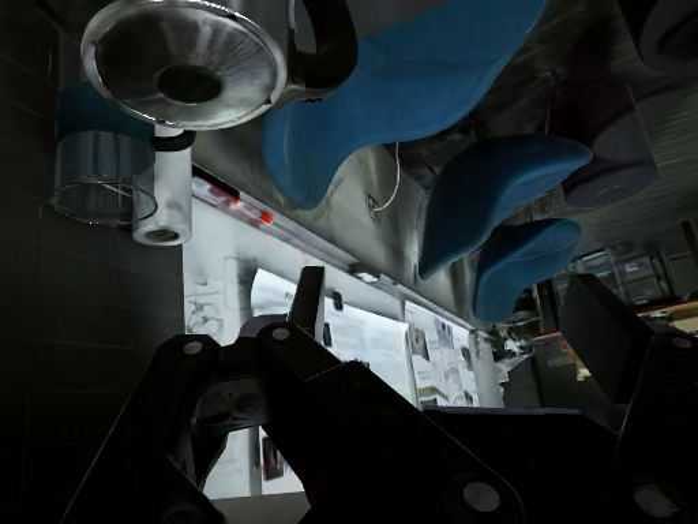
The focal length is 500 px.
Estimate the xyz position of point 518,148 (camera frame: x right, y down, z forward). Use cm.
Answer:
(63.2, -42.4, 186.7)

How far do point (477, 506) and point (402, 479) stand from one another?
0.037ft

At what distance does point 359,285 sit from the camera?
170.6 cm

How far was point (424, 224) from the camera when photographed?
2093 millimetres

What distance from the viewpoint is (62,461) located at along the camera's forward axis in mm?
465

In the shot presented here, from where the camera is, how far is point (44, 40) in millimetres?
560

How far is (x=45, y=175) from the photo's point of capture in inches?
20.59

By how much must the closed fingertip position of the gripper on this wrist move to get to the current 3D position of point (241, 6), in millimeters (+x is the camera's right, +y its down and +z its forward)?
(-87, -144, 99)

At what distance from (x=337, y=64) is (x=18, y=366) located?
38.2cm

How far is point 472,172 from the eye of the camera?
1.866 m

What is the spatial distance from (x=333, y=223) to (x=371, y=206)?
0.460 meters

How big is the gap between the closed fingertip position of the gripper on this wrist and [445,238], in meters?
1.754

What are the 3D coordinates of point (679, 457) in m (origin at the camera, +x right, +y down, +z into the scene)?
(0.051, 0.030, 0.077)

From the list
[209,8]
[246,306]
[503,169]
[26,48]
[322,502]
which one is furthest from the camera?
[503,169]

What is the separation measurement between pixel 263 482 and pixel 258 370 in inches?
36.03

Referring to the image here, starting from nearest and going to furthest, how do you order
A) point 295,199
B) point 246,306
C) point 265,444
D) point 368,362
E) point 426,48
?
1. point 265,444
2. point 246,306
3. point 295,199
4. point 426,48
5. point 368,362

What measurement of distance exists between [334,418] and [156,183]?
560mm

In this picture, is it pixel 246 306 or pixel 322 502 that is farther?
pixel 246 306

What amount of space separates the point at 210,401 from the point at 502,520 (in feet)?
0.217

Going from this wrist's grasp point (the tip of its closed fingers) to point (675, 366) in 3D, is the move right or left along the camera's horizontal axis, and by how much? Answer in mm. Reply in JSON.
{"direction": "right", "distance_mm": 39}

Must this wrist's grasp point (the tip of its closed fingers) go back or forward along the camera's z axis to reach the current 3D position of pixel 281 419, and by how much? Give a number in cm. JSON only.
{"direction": "back", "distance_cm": 5.1}

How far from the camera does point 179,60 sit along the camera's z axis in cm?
28.5

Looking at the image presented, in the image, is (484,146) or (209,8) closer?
(209,8)

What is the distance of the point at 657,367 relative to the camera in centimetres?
10.6

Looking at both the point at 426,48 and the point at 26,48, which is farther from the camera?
the point at 426,48

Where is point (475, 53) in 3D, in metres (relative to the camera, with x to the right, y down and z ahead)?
(0.343, -0.565, 1.363)

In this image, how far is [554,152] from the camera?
6.011ft
